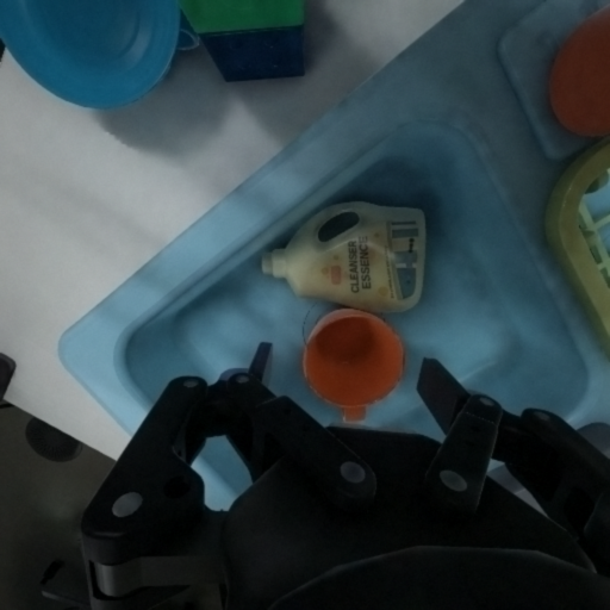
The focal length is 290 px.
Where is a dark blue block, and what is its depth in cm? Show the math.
Pixel: (234, 64)
Edge pixels: (211, 58), (304, 49)
Apparent size = sqrt((304 - 211)^2 + (58 - 49)^2) = 93 px
Real size: about 5.4 cm
Distance = focal length * real size / apparent size = 290 * 5.4 / 93 = 16.8 cm
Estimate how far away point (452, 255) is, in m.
0.182
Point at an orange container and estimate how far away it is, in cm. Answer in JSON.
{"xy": [353, 352], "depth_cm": 20.2}
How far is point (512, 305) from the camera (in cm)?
16.9
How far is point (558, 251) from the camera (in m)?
0.122
